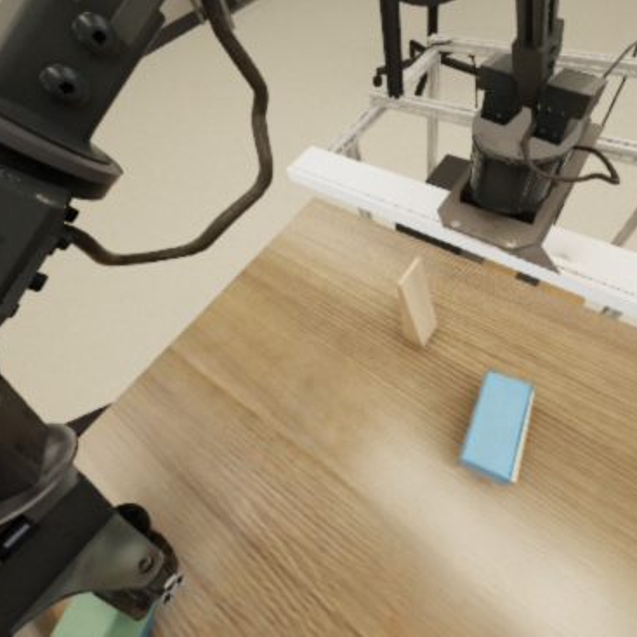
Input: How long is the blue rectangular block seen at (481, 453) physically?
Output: I'd put the blue rectangular block seen at (481, 453) at 63 millimetres.
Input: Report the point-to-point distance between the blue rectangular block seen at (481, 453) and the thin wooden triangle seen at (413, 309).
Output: The distance is about 108 millimetres.
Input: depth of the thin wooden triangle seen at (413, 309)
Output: About 261 millimetres.
